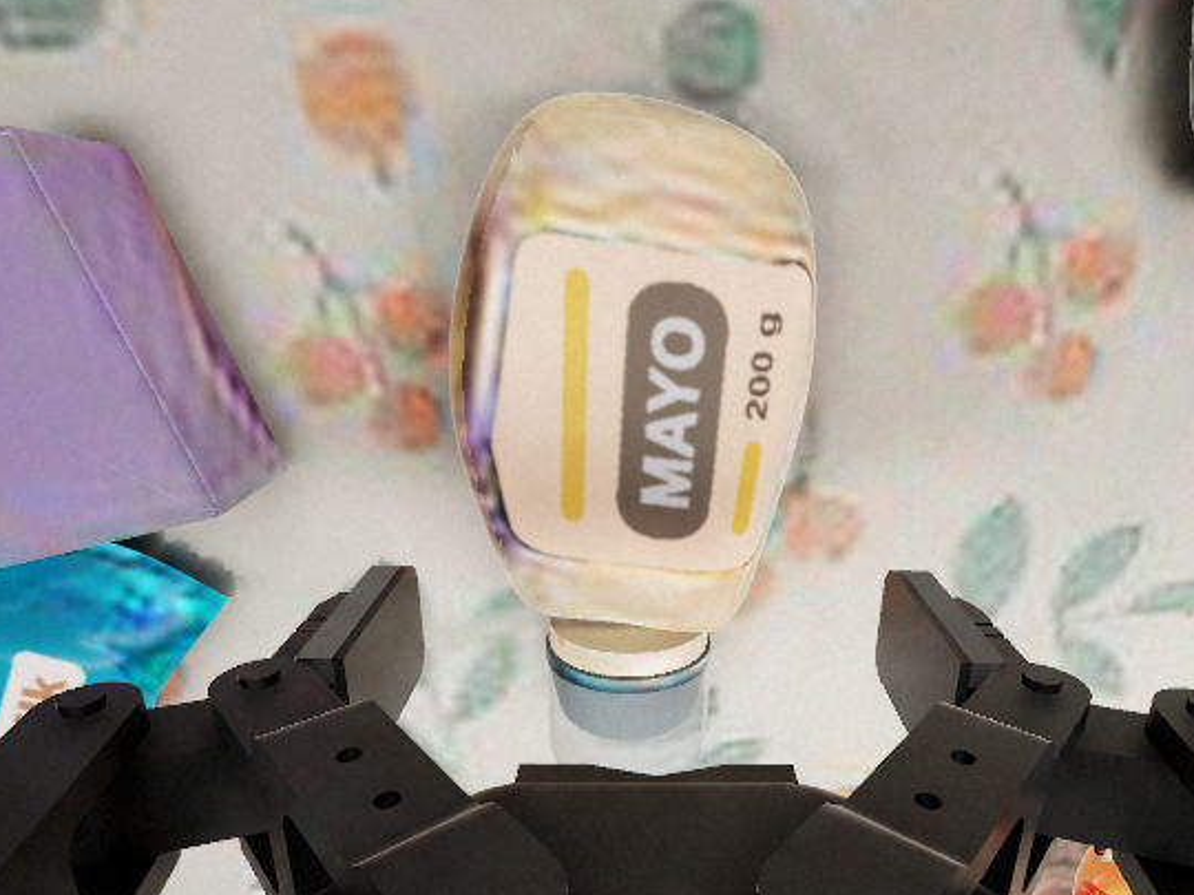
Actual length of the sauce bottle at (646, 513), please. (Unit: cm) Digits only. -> 12.2
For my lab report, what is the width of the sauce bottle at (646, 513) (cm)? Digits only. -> 7.8
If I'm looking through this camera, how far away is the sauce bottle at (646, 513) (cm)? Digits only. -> 18.0
